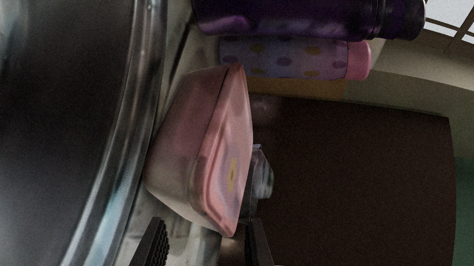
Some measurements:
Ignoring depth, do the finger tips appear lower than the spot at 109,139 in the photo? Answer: Yes.
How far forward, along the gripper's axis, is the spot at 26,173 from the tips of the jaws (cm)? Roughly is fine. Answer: 2 cm.
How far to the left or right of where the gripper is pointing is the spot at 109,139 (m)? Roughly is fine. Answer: 0.06 m left.
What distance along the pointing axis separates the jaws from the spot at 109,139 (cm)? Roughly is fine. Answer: 3 cm.
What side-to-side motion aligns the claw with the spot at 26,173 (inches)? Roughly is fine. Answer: 5 in left.
